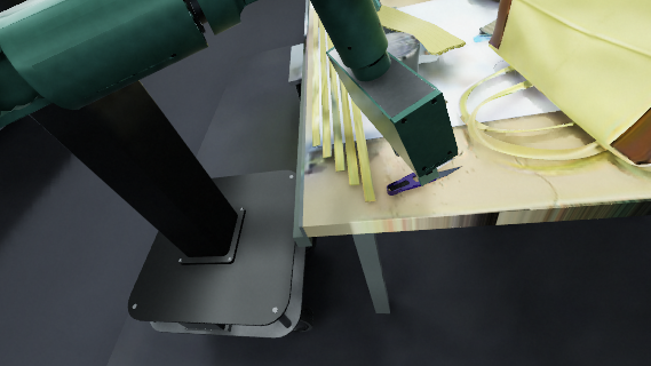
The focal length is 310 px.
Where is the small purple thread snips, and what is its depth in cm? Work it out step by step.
Location: (397, 187)
Edges: (386, 189), (413, 180)
Apparent size = √((413 − 386)² + (189 − 180)²) = 28 px
Actual size ≈ 3.9 cm
Depth = focal length × actual size / apparent size = 310 × 3.9 / 28 = 43.2 cm
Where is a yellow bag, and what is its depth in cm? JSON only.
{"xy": [595, 76], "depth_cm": 37.4}
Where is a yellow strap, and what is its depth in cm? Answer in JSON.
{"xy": [327, 148], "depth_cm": 51.8}
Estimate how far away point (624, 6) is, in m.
0.346
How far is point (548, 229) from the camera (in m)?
1.014
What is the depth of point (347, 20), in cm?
23.9
